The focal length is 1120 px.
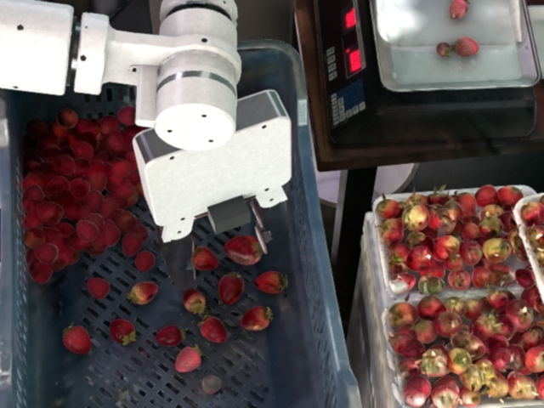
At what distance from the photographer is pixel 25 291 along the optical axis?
4.715 feet

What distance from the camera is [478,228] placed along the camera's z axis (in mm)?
1395

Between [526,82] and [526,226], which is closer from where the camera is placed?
[526,226]

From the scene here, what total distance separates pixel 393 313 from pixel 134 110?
0.461 m

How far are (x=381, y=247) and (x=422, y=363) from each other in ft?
0.551

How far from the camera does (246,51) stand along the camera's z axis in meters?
1.479

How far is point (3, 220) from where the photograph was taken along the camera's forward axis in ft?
4.416

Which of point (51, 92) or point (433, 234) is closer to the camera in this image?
point (51, 92)

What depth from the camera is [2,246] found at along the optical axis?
1.327 meters

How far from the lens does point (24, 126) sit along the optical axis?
153.6cm

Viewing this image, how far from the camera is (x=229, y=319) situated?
1.458m

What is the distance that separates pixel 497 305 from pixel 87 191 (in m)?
0.552

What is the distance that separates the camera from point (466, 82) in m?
1.651

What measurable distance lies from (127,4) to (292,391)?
0.722m

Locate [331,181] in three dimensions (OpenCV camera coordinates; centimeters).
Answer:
(13.5, -5.1, 253.1)

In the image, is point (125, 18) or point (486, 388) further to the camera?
point (125, 18)

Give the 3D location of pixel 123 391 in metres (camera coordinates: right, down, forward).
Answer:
(-0.184, 0.233, 1.396)

